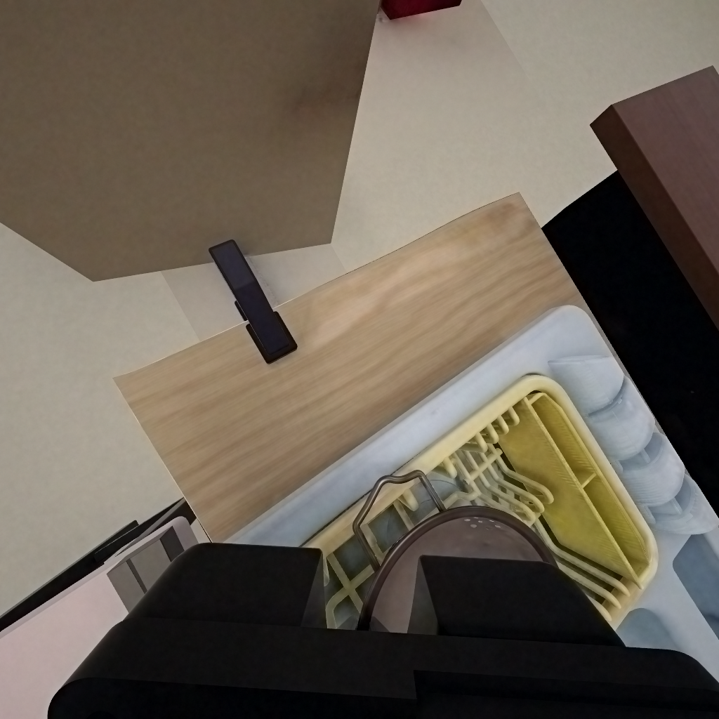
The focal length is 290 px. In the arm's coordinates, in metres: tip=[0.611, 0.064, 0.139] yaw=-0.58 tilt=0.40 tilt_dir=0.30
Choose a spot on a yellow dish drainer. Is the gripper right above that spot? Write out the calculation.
Yellow dish drainer: pixel (569, 459)
Where the gripper would land: (337, 553)
Offset right in the picture ≈ 0.128 m
Offset up in the picture ≈ 0.064 m
Picture right, in the arm's axes = (cos(yaw), sin(yaw)) = (cos(-0.58), sin(-0.58)) = (0.836, -0.548)
Picture up, in the arm's axes = (-sin(yaw), cos(yaw)) = (0.548, 0.836)
Move = offset right × picture right + offset up × picture up = 0.128 × (0.836, -0.548) + 0.064 × (0.548, 0.836) = (0.142, -0.017) m
Goal = tip + move = (0.611, 0.064) + (0.142, -0.017) = (0.753, 0.047) m
Distance to move = √(0.142² + (-0.017)²) = 0.143 m
Lined up (within 0.02 m)? 0.143 ≥ 0.02, so no
